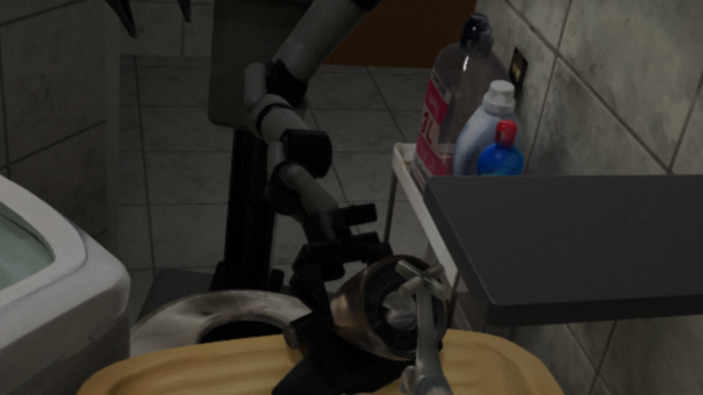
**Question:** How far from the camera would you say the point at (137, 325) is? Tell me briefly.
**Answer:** About 1.65 m.

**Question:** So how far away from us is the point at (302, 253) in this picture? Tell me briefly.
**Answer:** Approximately 1.13 m.

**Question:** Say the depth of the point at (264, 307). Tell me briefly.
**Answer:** It's roughly 1.66 m from the lens.

